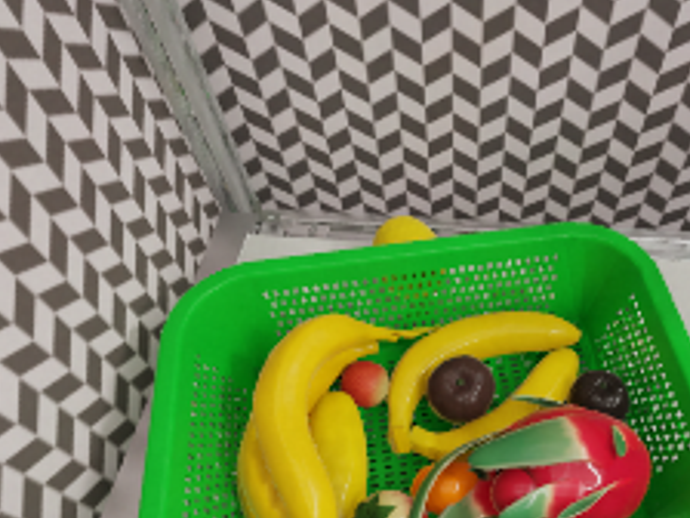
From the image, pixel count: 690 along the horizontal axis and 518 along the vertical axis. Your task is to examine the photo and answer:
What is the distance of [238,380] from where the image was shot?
1.616ft

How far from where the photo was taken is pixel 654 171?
54.7 cm

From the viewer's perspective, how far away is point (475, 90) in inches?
21.04

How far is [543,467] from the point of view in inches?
13.11

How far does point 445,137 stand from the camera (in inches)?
22.83

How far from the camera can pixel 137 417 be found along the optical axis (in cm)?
53.0

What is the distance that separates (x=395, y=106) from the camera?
0.57 meters

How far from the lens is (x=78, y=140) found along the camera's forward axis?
0.48 metres
